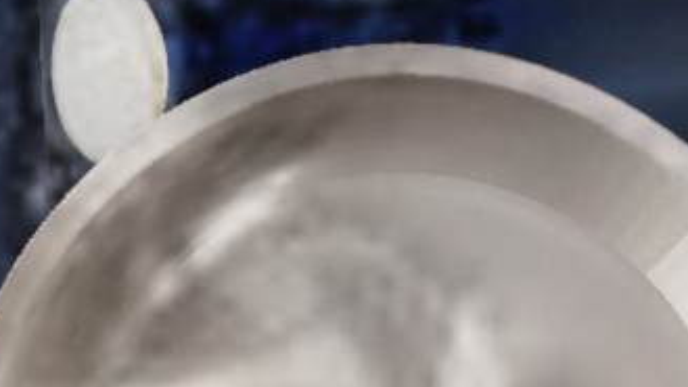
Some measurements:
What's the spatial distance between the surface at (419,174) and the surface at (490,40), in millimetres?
roughly 29 mm

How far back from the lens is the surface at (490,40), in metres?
Approximately 0.189 m.

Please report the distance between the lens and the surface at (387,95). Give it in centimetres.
Maybe 15.3 cm.

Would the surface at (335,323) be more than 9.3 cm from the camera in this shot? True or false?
true

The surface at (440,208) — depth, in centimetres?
Its depth is about 17.1 cm.

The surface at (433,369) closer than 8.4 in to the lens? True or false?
true

